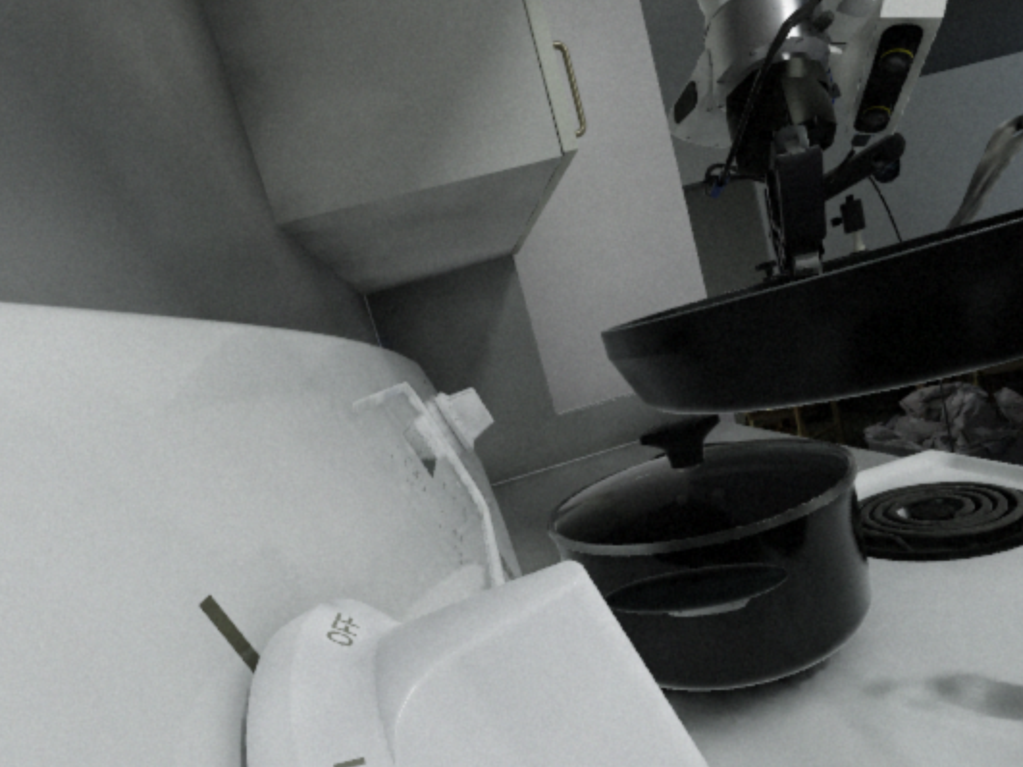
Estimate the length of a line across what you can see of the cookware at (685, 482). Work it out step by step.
Real span ≈ 22.9 cm
Opposite edges: (553, 509), (847, 451)
Span in the image = sqrt((847 - 553)^2 + (509 - 451)^2) = 300 px
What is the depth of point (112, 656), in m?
0.05
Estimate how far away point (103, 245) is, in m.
0.27
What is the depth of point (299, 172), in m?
0.62
